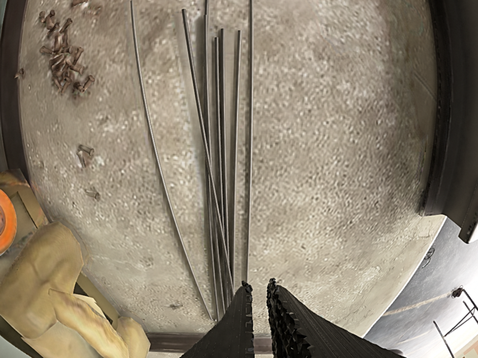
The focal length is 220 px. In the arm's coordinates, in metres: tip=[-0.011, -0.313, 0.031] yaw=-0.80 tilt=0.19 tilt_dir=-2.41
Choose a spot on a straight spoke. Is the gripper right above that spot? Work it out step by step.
Straight spoke: pixel (235, 164)
Going straight down, the gripper lands at: (253, 219)
Error right in the picture ~ -0.012 m
Error up in the picture ~ 0.041 m
Picture right, in the arm's axes = (cos(yaw), sin(yaw)) = (cos(-0.80), sin(-0.80)) = (0.697, -0.717)
Picture up, in the arm's axes = (-sin(yaw), cos(yaw)) = (0.717, 0.697)
Move = error right * picture right + error up * picture up = -0.012 * (0.697, -0.717) + 0.041 * (0.717, 0.697) = (0.021, 0.037) m
Goal = tip + move = (-0.011, -0.313) + (0.021, 0.037) = (0.010, -0.276) m
Distance to move = sqrt(0.021**2 + 0.037**2) = 0.043 m
Lined up (within 0.02 m)? 0.043 >= 0.02, so no
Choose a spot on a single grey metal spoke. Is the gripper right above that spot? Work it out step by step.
Single grey metal spoke: pixel (251, 17)
Going straight down, the gripper lands at: (253, 219)
Error right in the picture ~ -0.003 m
Error up in the picture ~ 0.123 m
Picture right, in the arm's axes = (cos(yaw), sin(yaw)) = (cos(-0.80), sin(-0.80)) = (0.697, -0.717)
Picture up, in the arm's axes = (-sin(yaw), cos(yaw)) = (0.717, 0.697)
Move = error right * picture right + error up * picture up = -0.003 * (0.697, -0.717) + 0.123 * (0.717, 0.697) = (0.086, 0.088) m
Goal = tip + move = (-0.011, -0.313) + (0.086, 0.088) = (0.075, -0.225) m
Distance to move = sqrt(0.086**2 + 0.088**2) = 0.123 m
Lined up (within 0.02 m)? 0.123 >= 0.02, so no
